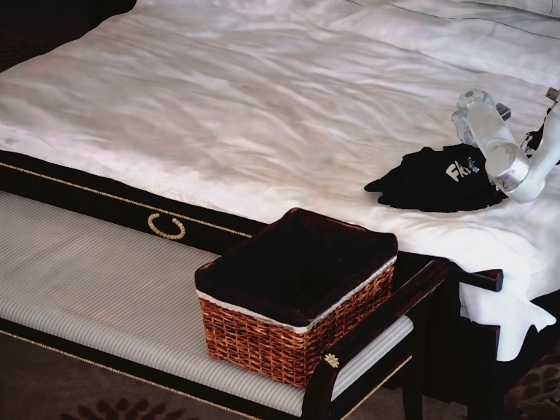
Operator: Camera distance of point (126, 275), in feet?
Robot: ~15.5 feet
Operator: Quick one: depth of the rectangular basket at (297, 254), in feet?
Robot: ~15.0 feet
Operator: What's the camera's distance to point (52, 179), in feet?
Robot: ~16.7 feet
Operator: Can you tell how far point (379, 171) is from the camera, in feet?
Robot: ~15.9 feet
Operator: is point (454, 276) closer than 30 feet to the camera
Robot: yep
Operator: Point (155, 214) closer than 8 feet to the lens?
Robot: nope
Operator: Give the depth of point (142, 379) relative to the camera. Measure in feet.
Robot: ~14.6 feet
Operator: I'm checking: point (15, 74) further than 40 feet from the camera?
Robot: nope
